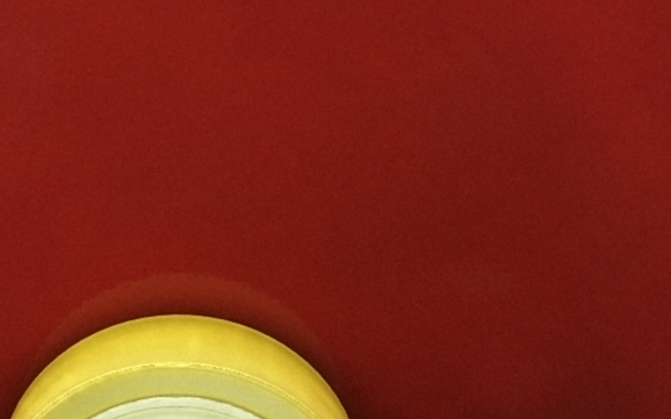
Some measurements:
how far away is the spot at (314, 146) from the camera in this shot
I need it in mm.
Roughly 194 mm.
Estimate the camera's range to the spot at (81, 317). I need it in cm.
I'd say 20 cm.
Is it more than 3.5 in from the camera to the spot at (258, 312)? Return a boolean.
True
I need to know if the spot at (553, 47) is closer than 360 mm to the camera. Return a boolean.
True
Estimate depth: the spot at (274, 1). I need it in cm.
The spot at (274, 1) sits about 19 cm away.
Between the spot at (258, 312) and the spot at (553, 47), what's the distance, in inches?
2 in or so.
